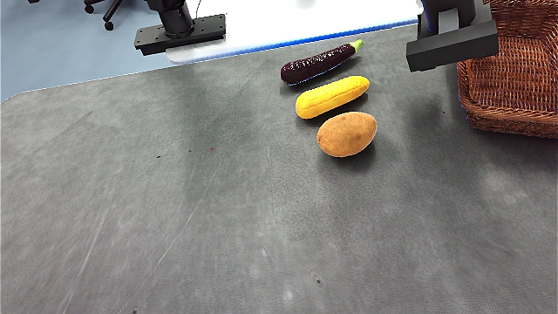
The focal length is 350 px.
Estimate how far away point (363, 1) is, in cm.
78.3
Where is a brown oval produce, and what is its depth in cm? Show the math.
Location: (335, 139)
Opposite edges: (317, 141), (376, 127)
Size in the image = √((376 − 317)² + (141 − 127)²) = 61 px
Real size ≈ 8.6 cm
Distance = focal length × real size / size in the image = 350 × 8.6 / 61 = 49.3 cm
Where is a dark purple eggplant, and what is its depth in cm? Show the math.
Location: (340, 54)
Opposite edges: (280, 77), (356, 52)
Size in the image = √((356 − 280)² + (77 − 52)²) = 80 px
Real size ≈ 15.1 cm
Distance = focal length × real size / size in the image = 350 × 15.1 / 80 = 66.1 cm
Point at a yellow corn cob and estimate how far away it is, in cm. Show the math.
Location: (306, 100)
Opposite edges: (296, 110), (367, 79)
Size in the image = √((367 − 296)² + (110 − 79)²) = 77 px
Real size ≈ 13.1 cm
Distance = focal length × real size / size in the image = 350 × 13.1 / 77 = 59.5 cm
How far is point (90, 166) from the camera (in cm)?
57.8
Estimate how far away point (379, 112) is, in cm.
57.2
